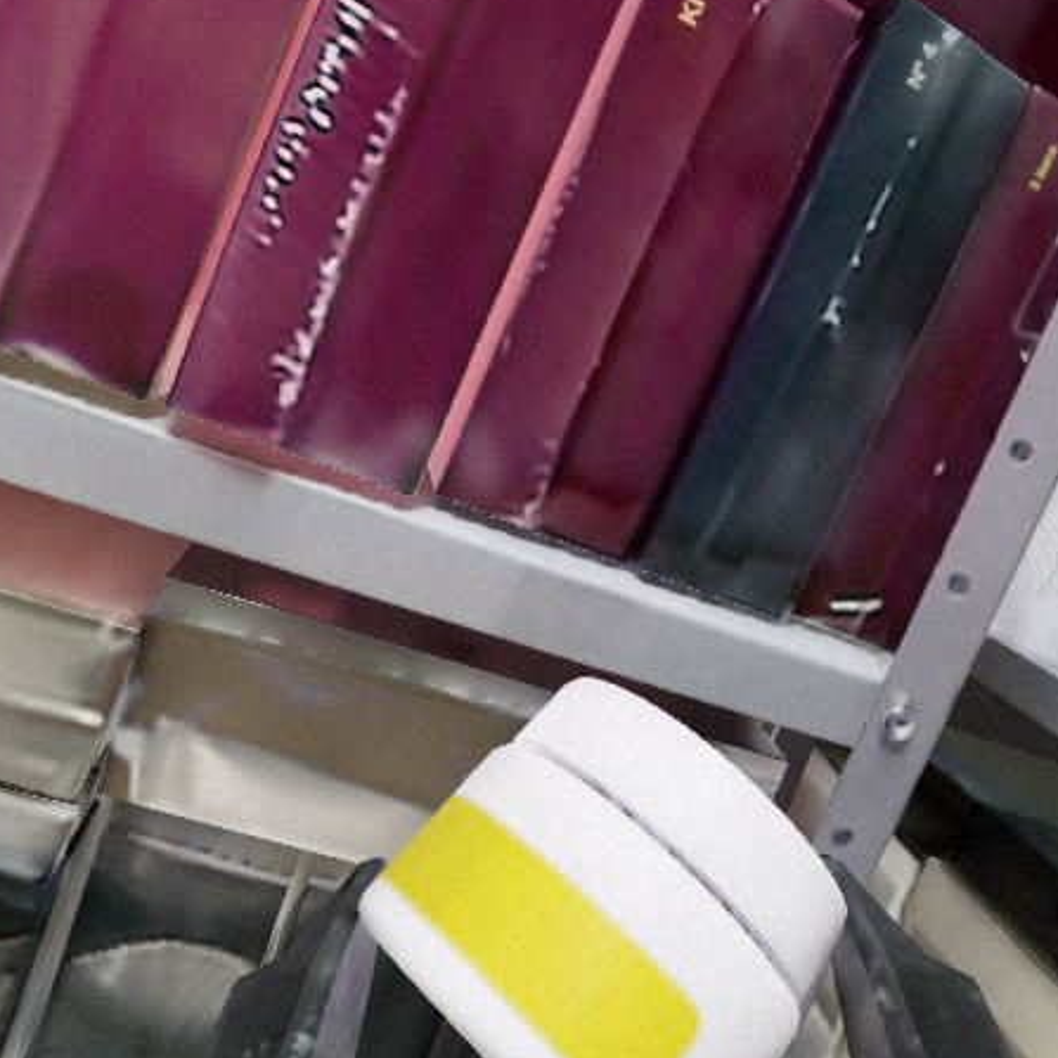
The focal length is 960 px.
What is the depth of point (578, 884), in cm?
12.5
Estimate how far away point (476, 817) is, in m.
0.14
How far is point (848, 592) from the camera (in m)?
0.37
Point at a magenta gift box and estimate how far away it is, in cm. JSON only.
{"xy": [363, 344], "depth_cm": 29.3}
